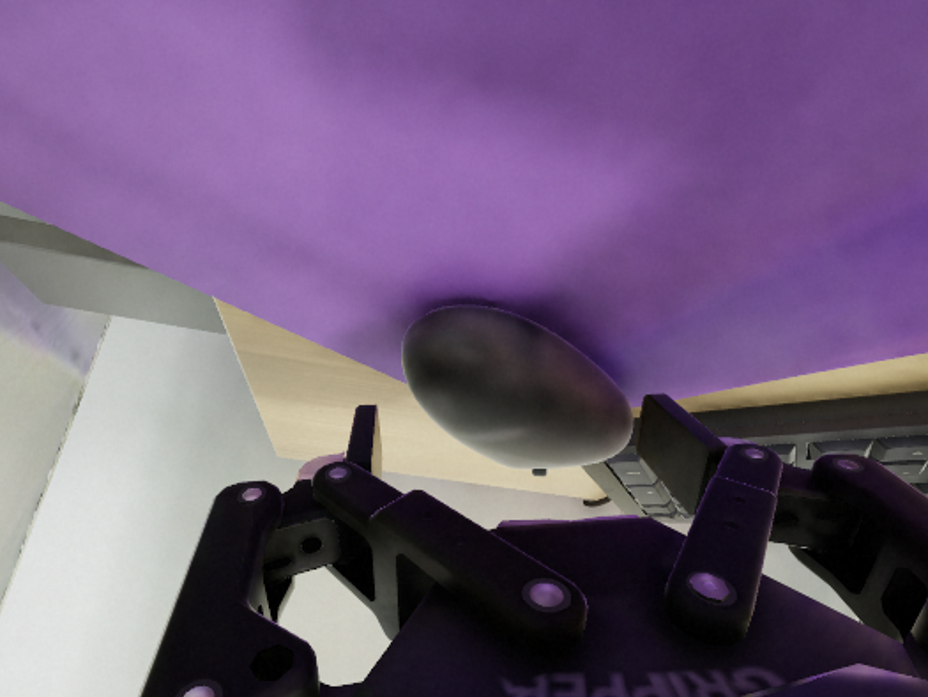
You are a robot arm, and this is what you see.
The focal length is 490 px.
1. how far forward along the gripper's axis is the surface at [68, 407] relative to the finger tips
Use millimetres. Answer in a sentence.
To be level with the surface at [68, 407], the gripper must still advance 108 millimetres.
2. How far to the side of the end effector does the surface at [688, 407] lie (millimetres)? Answer in a sentence.
The left-right offset of the surface at [688, 407] with respect to the end effector is 88 millimetres right.
3. Move the jaws to point at the surface at [68, 407]: how far each way (millimetres)? Answer in a sentence.
To aim the arm at the surface at [68, 407], jog it 225 millimetres left and 46 millimetres down.
4. Measure how far the surface at [688, 407] sits above or below the gripper's centerline in the wrist view. Use millimetres. Answer in a sentence.
The up/down offset of the surface at [688, 407] from the tool axis, in the gripper's frame, is 18 millimetres down.
